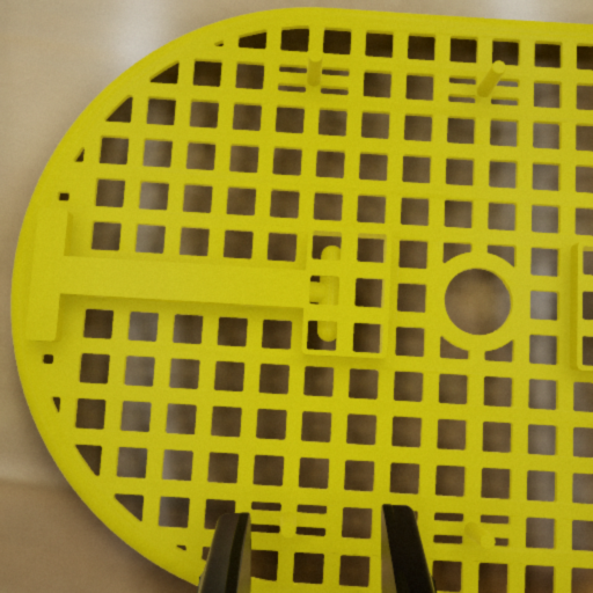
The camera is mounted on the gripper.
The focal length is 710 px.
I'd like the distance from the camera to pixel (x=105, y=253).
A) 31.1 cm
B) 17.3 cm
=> B
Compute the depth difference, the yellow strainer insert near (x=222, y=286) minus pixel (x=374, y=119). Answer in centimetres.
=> -2.6 cm.
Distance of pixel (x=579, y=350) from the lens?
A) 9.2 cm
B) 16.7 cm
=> B
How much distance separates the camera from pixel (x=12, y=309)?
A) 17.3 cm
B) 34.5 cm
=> A
